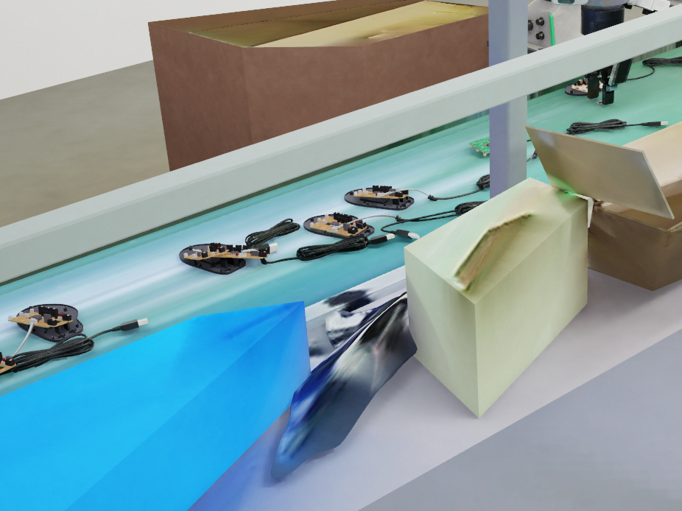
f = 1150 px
Which is further into the scene, the circuit board at (347, 229) or the carton at (462, 305)? Answer in a sentence.
In terms of distance to the camera, between the circuit board at (347, 229) and the carton at (462, 305) the larger belongs to the circuit board.

Which is further into the scene, the spot at (314, 32) or the spot at (588, 181)? Answer in a sentence.
In terms of distance to the camera, between the spot at (314, 32) and the spot at (588, 181) the larger belongs to the spot at (314, 32).

Which is further into the scene, the spot at (245, 424) or the spot at (437, 67)? Answer in a sentence.
In terms of distance to the camera, between the spot at (245, 424) and the spot at (437, 67) the larger belongs to the spot at (437, 67).

Which is further into the scene, the spot at (60, 314) or the spot at (283, 317)? Answer in a sentence.
In terms of distance to the camera, between the spot at (60, 314) and the spot at (283, 317) the larger belongs to the spot at (60, 314).

Please tell me the depth of the spot at (640, 208) as seen from the camera. Answer in a sentence.
The camera is separated from the spot at (640, 208) by 1.29 meters.

How far is it from the circuit board at (347, 229) over to the carton at (462, 305)? Answer in a sentence.
The circuit board at (347, 229) and the carton at (462, 305) are 0.49 meters apart.

Distance from the spot at (314, 32) to the spot at (437, 67)? Answer in a sentence.
The distance of the spot at (437, 67) from the spot at (314, 32) is about 0.28 meters.

